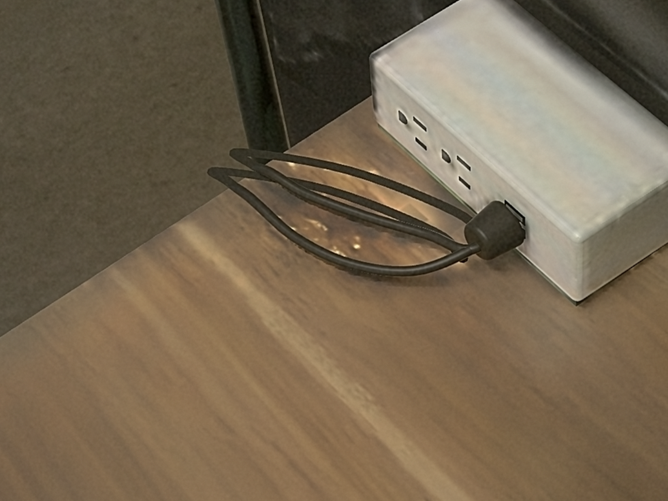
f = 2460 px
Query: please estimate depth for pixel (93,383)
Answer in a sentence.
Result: Pixel (93,383) sits about 103.7 centimetres away.
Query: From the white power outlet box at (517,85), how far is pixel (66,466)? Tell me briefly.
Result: About 25.2 centimetres, straight-line.
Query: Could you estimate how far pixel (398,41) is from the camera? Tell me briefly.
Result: Roughly 107.9 centimetres.
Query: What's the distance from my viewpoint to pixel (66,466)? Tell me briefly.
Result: 101.2 centimetres or so.
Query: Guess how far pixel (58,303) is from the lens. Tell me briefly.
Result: Roughly 106.6 centimetres from the viewpoint.
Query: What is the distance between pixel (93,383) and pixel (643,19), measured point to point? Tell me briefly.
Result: ~27.4 centimetres
